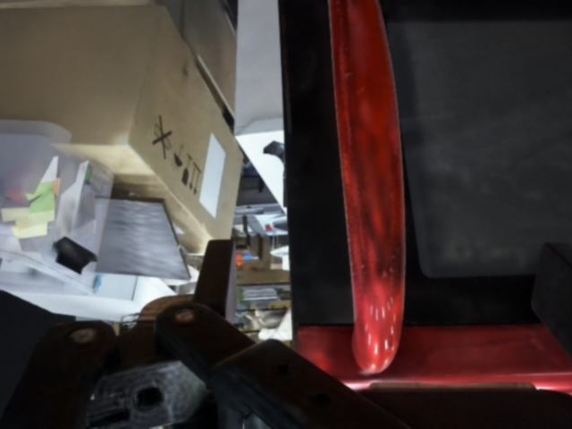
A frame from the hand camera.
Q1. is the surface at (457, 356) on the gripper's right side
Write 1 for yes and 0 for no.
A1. 1

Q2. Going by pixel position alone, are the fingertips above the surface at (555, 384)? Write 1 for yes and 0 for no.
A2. 1

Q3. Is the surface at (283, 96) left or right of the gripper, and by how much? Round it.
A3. Left 1in

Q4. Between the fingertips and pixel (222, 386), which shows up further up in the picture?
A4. The fingertips

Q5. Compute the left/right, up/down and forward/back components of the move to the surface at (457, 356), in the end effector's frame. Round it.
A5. Right 2in; down 3in; forward 2in

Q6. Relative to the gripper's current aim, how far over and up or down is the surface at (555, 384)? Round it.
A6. Right 3in; down 3in

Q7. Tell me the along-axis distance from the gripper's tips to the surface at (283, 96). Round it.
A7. Roughly 5in

